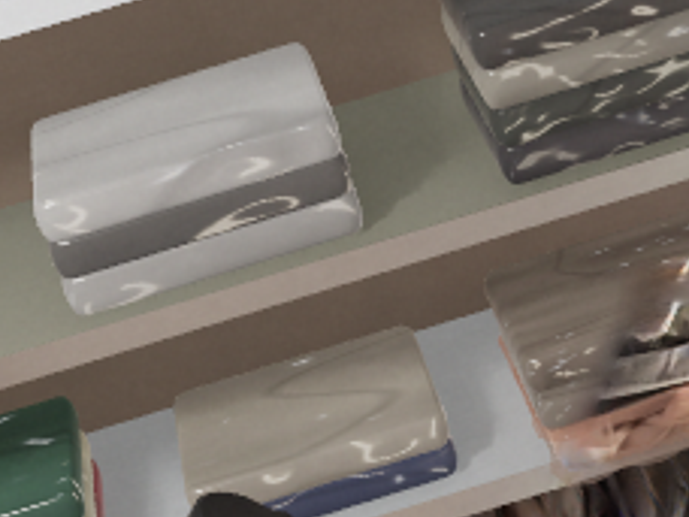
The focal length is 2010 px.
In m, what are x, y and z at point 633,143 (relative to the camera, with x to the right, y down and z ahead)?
(0.338, -0.135, 2.355)

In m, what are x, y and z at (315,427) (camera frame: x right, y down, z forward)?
(-0.036, 0.213, 2.533)

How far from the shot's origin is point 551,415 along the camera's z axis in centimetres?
243.9

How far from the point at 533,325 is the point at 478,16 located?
421 mm

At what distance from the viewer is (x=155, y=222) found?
2.308m

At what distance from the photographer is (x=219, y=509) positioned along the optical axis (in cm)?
186.4

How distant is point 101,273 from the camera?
232.9cm

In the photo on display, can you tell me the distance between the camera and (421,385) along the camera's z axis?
255.6 centimetres

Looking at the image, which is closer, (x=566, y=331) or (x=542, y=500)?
(x=566, y=331)

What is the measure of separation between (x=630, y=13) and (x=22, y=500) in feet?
3.077

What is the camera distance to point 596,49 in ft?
7.534

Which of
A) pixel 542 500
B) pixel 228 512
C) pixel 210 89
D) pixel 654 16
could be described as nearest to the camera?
pixel 228 512

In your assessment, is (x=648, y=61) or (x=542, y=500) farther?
(x=542, y=500)

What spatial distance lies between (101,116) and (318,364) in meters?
0.456

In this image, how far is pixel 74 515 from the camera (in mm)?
2468

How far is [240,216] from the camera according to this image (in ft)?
7.608

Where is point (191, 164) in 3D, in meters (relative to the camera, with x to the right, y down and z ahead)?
(-0.172, -0.106, 2.286)

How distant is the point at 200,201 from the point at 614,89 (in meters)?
0.493

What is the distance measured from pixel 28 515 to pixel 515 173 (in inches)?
28.45

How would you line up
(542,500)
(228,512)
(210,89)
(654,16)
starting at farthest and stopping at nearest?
(542,500), (210,89), (654,16), (228,512)

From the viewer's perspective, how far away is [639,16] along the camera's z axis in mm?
2287

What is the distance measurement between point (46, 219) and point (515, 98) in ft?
1.806
